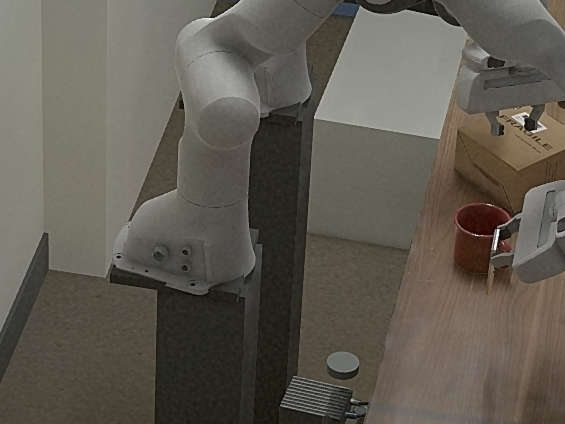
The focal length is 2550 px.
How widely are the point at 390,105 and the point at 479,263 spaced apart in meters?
1.442

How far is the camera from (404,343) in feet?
12.720

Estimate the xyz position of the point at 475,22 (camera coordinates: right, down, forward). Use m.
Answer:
(0.275, -0.270, 3.625)

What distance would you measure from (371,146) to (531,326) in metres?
1.493

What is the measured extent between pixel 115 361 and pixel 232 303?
123.2 centimetres

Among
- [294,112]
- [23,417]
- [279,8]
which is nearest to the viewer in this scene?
[279,8]

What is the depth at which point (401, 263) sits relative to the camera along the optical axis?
5.466 m

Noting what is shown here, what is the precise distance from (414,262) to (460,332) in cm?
18.4

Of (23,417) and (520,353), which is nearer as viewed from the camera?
(520,353)

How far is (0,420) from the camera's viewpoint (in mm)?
4997

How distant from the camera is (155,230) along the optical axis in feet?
12.910

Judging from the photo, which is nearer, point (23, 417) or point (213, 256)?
point (213, 256)

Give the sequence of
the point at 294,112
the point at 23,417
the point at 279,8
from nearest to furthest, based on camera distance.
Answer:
the point at 279,8 → the point at 294,112 → the point at 23,417

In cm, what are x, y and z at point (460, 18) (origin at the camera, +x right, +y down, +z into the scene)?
(25.5, -27.7, 364.4)

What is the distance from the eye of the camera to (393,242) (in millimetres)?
5504

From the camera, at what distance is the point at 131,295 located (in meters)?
5.334

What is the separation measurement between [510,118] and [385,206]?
1247 mm

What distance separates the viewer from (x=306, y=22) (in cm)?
371.4

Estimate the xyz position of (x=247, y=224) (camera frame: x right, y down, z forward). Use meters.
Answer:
(-0.054, 0.019, 3.956)

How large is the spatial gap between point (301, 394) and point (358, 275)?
0.905 meters

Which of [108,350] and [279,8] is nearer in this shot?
[279,8]

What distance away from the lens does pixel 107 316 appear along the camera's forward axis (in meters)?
5.274

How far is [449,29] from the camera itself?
223.26 inches
